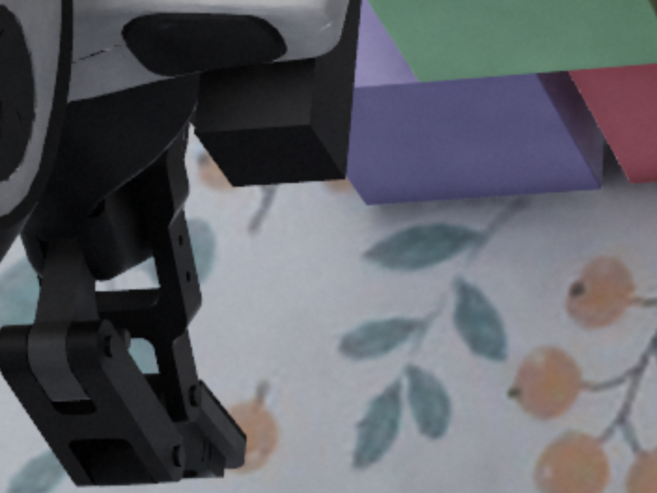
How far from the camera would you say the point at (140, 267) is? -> Approximately 122.1 cm
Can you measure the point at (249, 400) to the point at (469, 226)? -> Approximately 7.9 cm
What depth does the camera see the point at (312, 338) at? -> Approximately 119.3 cm
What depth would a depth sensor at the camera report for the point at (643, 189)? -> Approximately 118.2 cm
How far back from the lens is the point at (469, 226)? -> Approximately 119.4 cm
